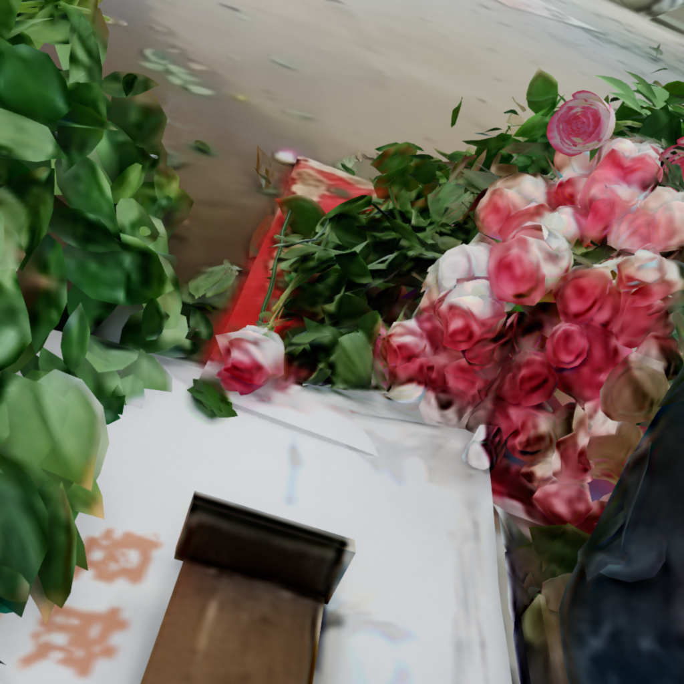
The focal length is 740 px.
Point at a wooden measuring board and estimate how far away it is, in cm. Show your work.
Location: (275, 586)
Edges: (173, 589), (319, 633)
Apparent size = √((319 − 173)² + (633 − 589)²) = 152 px
True size ≈ 7.6 cm
Depth = focal length × true size ÷ apparent size = 740 × 7.6 ÷ 152 = 37.0 cm
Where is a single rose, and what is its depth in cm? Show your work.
Location: (242, 353)
Edges: (249, 394), (250, 331)
Apparent size = √((250 − 249)² + (394 − 331)²) = 63 px
True size ≈ 4.5 cm
Depth = focal length × true size ÷ apparent size = 740 × 4.5 ÷ 63 = 52.9 cm
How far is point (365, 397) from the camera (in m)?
0.564
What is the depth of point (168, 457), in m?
0.454
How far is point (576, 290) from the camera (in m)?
0.475
